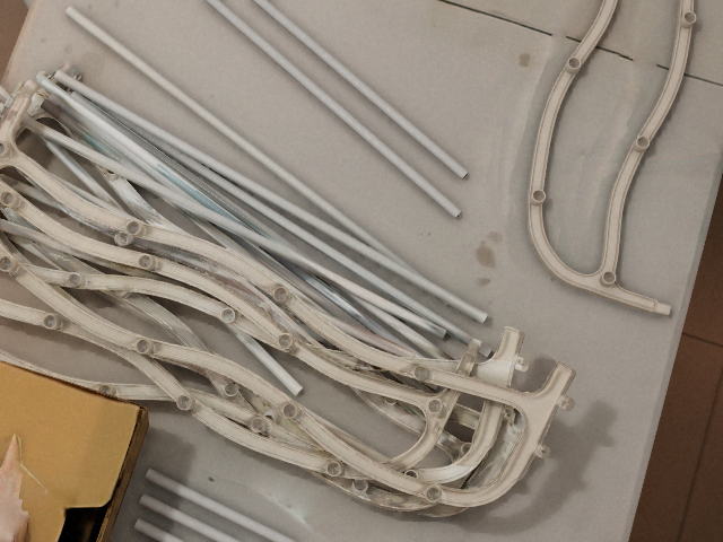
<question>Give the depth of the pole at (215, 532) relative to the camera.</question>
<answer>It's about 1.32m away.</answer>
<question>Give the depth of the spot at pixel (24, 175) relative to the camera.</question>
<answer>It's about 1.34m away.</answer>
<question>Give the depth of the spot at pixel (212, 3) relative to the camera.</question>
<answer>It's about 1.45m away.</answer>
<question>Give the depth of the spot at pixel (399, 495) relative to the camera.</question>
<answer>It's about 1.30m away.</answer>
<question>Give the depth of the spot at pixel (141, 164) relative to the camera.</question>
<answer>It's about 1.39m away.</answer>
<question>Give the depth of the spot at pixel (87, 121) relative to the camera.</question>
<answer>It's about 1.39m away.</answer>
